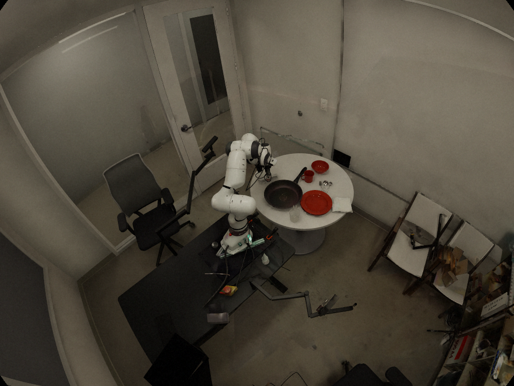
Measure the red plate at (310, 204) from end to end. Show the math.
Actual size ≈ 25.9 cm
Opposite edges: (300, 202), (332, 202)
Size in pixels = 332 − 300 = 32 px
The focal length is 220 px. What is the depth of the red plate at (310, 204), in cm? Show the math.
Depth = focal length × actual size ÷ size in pixels = 220 × 25.9 ÷ 32 = 178.1 cm
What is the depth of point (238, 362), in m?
1.492
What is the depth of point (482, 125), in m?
0.882
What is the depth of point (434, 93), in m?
1.078
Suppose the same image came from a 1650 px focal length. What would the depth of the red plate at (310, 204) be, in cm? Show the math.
Depth = focal length × actual size ÷ size in pixels = 1650 × 25.9 ÷ 32 = 1335.5 cm
